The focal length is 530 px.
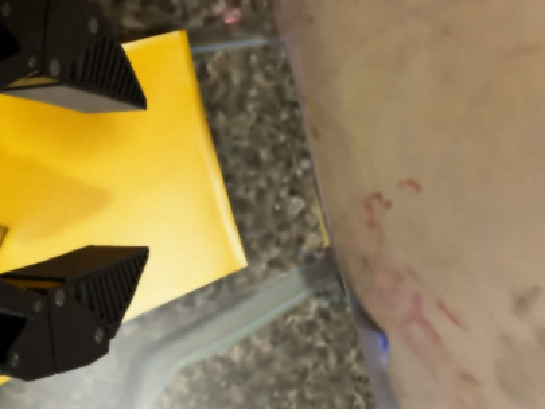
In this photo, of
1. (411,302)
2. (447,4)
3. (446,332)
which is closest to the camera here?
(447,4)

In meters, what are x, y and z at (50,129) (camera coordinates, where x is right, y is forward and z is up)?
(-0.108, 0.240, 0.035)

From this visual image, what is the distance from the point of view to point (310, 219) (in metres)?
0.334

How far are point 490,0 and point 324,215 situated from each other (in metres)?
0.188

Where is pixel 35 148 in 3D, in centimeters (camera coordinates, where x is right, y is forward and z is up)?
(-11.5, 23.8, 2.6)

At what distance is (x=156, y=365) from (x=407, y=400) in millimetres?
162

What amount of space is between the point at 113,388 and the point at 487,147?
237 millimetres

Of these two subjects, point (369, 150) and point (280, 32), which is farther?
point (280, 32)

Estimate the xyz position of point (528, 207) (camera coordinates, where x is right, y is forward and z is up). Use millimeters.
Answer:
(101, 193, -2)

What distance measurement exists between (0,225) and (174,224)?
90 mm

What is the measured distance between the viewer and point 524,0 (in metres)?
0.164

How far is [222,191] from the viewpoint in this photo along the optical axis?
0.275 metres

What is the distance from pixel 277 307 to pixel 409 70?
16.9cm

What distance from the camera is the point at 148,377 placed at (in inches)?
11.53

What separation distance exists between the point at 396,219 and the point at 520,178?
92 mm

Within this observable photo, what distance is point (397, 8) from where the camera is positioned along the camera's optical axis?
0.741 feet

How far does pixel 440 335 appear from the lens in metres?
0.271

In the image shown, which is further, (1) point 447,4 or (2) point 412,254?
(2) point 412,254

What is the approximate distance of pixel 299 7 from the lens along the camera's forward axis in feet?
0.981

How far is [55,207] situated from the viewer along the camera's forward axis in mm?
245

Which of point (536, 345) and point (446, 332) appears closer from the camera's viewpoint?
point (536, 345)

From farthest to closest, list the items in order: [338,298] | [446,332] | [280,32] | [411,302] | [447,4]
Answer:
[338,298], [280,32], [411,302], [446,332], [447,4]

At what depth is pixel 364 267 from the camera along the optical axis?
1.057ft
